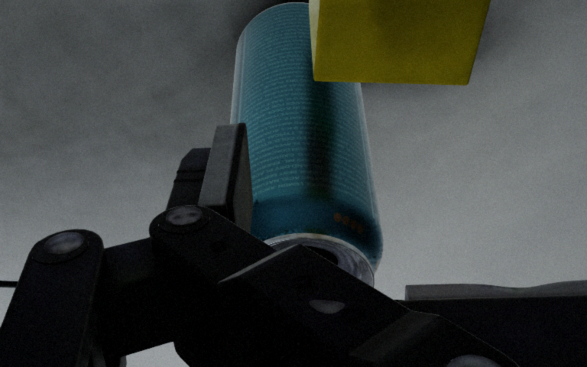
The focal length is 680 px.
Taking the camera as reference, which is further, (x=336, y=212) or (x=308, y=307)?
(x=336, y=212)

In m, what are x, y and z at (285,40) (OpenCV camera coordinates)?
(-0.004, -0.068, 0.323)

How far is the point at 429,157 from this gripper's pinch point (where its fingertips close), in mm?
274

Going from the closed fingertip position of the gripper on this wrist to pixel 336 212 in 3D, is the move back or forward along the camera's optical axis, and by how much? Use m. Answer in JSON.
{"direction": "forward", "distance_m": 0.079}

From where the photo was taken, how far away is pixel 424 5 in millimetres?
198

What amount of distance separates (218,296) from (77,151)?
1.168 feet

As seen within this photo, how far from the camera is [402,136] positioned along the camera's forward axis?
1.390 feet

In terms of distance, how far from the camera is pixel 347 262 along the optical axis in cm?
25.4

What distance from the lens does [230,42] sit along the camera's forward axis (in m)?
0.38

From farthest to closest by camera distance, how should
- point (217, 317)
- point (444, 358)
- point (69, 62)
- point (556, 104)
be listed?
1. point (556, 104)
2. point (69, 62)
3. point (217, 317)
4. point (444, 358)

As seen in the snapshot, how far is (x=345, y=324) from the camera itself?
0.268 ft

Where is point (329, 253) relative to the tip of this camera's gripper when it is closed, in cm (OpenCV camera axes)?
(-1.6, 4.4, 13.9)

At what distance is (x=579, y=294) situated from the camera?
9.5 cm

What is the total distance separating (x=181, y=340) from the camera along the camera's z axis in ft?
0.39

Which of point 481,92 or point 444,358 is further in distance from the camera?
point 481,92

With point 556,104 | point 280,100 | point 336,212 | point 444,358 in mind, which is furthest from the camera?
point 556,104

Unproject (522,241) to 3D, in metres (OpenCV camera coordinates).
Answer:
(0.166, 0.042, 0.493)

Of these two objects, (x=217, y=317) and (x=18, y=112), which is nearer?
(x=217, y=317)

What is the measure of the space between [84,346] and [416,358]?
0.04 meters

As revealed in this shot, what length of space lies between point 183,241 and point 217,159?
0.105ft

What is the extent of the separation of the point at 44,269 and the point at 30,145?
34.8 centimetres

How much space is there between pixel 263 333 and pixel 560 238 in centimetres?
44.4

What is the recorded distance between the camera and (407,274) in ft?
1.69

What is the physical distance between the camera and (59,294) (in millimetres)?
97

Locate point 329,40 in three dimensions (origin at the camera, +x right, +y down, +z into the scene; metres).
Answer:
(0.011, -0.043, 0.206)

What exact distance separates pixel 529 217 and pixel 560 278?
7.9 cm

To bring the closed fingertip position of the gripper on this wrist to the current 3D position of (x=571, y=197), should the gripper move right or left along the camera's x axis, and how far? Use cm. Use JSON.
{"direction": "right", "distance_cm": 15.6}
